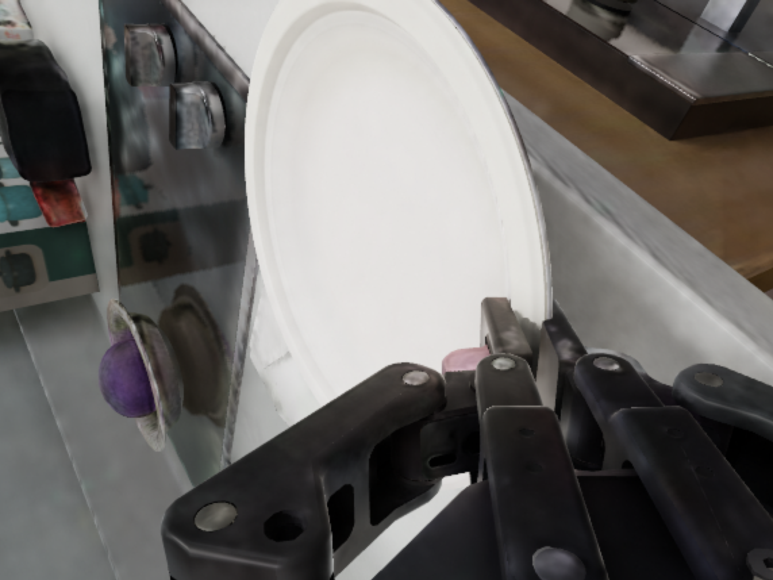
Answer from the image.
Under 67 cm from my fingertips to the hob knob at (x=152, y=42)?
yes
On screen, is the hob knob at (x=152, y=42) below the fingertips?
no
